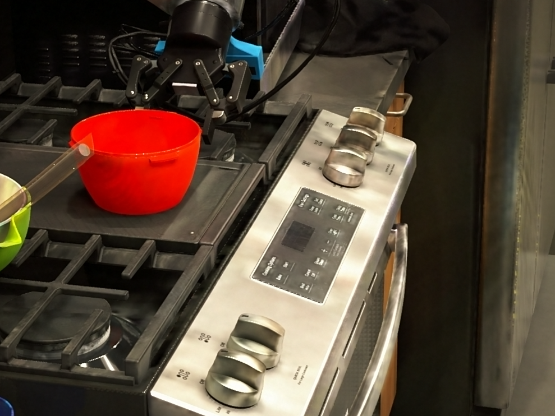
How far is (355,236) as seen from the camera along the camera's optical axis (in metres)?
1.630

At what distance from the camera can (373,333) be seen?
194.6cm

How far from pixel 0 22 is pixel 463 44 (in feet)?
2.714

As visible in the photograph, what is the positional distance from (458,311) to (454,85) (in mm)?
455

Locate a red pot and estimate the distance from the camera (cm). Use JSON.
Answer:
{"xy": [131, 152], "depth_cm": 165.4}

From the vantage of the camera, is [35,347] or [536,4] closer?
[35,347]

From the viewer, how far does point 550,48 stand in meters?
2.993

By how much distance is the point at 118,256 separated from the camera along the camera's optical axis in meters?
1.507

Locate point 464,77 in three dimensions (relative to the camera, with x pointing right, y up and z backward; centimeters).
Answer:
(33.6, 23.4, -263.2)

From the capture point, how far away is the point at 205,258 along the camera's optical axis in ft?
4.788

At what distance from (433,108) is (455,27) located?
15.8 centimetres

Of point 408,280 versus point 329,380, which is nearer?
point 329,380

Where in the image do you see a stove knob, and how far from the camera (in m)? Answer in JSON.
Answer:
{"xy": [238, 375], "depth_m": 1.276}

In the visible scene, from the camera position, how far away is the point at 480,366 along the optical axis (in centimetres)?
284.9

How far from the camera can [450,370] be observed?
2870 millimetres

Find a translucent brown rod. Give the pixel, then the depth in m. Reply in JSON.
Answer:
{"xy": [75, 154], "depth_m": 1.311}

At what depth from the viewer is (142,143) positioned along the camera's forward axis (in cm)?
165.4

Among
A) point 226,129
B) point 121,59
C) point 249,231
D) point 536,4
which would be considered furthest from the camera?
point 536,4

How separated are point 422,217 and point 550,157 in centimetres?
62.7

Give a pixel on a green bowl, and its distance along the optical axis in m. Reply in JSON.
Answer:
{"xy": [0, 254], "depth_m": 1.356}

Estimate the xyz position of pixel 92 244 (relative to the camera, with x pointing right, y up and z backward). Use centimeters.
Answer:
(-18.8, -3.7, -149.0)

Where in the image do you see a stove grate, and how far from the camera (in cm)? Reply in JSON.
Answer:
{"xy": [120, 99], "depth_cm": 190.2}
